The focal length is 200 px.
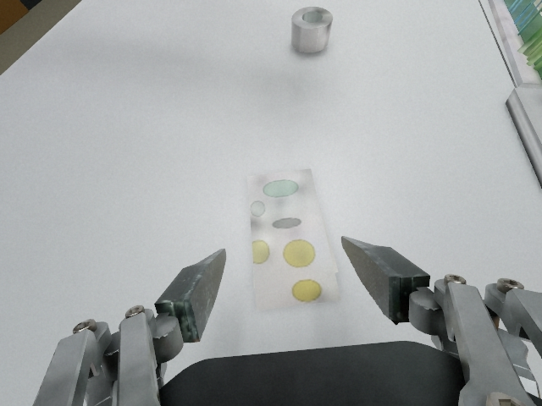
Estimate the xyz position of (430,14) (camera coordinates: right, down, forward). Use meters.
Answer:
(0.280, -0.331, 0.346)

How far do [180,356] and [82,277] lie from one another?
0.127 metres

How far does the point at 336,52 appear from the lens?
31.6cm

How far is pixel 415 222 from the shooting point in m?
0.198

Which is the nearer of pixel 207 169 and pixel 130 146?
pixel 207 169

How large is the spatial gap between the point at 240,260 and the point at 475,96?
14.51 inches

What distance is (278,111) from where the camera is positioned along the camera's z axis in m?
0.270

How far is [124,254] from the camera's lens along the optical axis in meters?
0.200

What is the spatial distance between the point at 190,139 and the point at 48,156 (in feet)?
0.621

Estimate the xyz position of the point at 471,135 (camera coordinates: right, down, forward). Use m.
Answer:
(0.241, -0.081, 0.237)

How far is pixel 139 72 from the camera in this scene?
0.322 m

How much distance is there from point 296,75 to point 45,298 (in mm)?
397

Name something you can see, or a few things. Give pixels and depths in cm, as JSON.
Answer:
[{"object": "small grey tape roll", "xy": [311, 35], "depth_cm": 29.7}, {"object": "sticker sheet", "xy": [278, 215], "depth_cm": 20.0}]

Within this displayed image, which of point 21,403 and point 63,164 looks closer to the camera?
point 21,403

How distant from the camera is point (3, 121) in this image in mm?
291

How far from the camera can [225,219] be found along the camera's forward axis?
210 millimetres

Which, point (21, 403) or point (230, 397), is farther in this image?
point (21, 403)

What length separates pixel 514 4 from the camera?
318 mm
